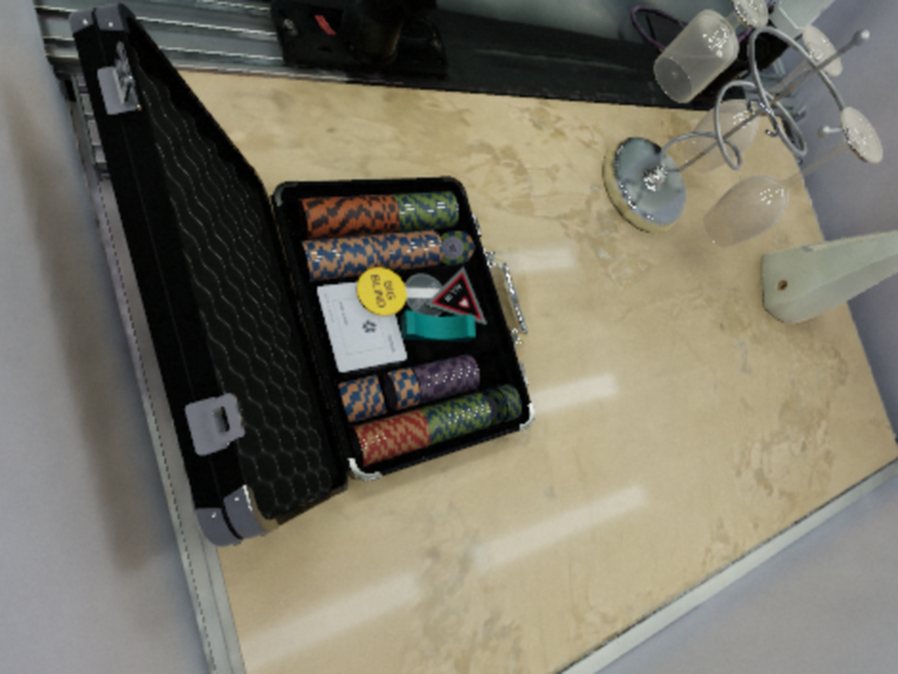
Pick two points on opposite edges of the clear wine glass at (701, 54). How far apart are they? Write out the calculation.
Actual span: about 6.6 cm
Edge pixels: (680, 33), (720, 73)
Span in pixels = sqrt((720 - 680)^2 + (73 - 33)^2) = 57 px
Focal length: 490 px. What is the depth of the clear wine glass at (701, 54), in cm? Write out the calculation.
Depth = focal length * actual span / span in pixels = 490 * 6.6 / 57 = 56.7 cm
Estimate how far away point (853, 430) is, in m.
0.88
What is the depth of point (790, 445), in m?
0.79
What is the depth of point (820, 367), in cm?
87.3
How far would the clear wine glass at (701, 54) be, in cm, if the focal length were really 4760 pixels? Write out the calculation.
Depth = focal length * actual span / span in pixels = 4760 * 6.6 / 57 = 551.2 cm
